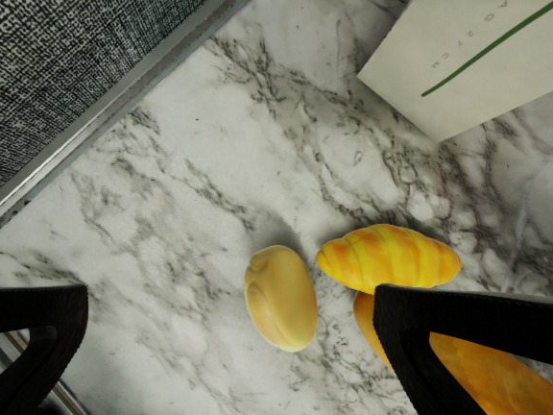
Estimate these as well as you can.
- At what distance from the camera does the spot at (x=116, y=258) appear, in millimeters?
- Its depth is about 232 millimeters.
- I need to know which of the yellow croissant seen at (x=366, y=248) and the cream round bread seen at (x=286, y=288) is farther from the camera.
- The farther one is the yellow croissant.
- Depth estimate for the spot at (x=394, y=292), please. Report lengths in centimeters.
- Its depth is about 6.9 centimeters.
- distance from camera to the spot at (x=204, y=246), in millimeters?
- Its depth is about 246 millimeters.
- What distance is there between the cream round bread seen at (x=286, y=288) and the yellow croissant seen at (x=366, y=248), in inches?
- 3.1 inches or so.
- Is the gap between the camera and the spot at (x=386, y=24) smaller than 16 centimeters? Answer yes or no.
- No
